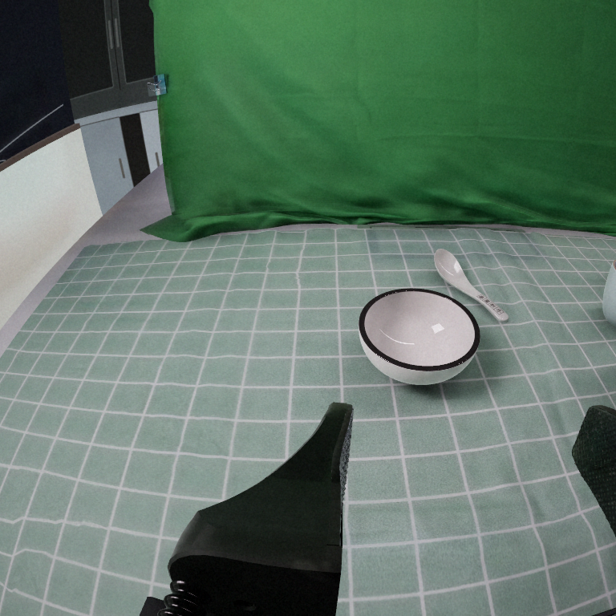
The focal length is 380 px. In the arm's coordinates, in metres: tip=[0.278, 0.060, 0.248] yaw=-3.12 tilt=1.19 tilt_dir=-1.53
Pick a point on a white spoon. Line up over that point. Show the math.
White spoon: pixel (444, 263)
Going straight down, the gripper lands at: (406, 557)
Error right in the picture ≈ 0.070 m
Error up in the picture ≈ 0.358 m
Picture right, in the arm's axes = (cos(yaw), sin(yaw)) = (cos(-3.12), sin(-3.12)) = (-1.000, -0.022)
Picture up, in the arm's axes = (-sin(yaw), cos(yaw)) = (0.022, -1.000)
Move = error right × picture right + error up × picture up = 0.070 × (-1.000, -0.022) + 0.358 × (0.022, -1.000) = (-0.062, -0.360) m
Goal = tip + move = (0.278, 0.060) + (-0.062, -0.360) = (0.216, -0.300) m
Length of the move = √((-0.062)² + (-0.360)²) = 0.365 m
Already lined up (within 0.02 m)? 0.365 ≥ 0.02, so no
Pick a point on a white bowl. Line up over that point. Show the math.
White bowl: pixel (397, 347)
Going straight down, the gripper lands at: (406, 557)
Error right in the picture ≈ -0.002 m
Error up in the picture ≈ 0.203 m
Picture right, in the arm's axes = (cos(yaw), sin(yaw)) = (cos(-3.12), sin(-3.12)) = (-1.000, -0.022)
Picture up, in the arm's axes = (-sin(yaw), cos(yaw)) = (0.022, -1.000)
Move = error right × picture right + error up × picture up = -0.002 × (-1.000, -0.022) + 0.203 × (0.022, -1.000) = (0.006, -0.203) m
Goal = tip + move = (0.278, 0.060) + (0.006, -0.203) = (0.284, -0.143) m
Length of the move = √(0.006² + (-0.203)²) = 0.203 m
Already lined up (within 0.02 m)? 0.203 ≥ 0.02, so no
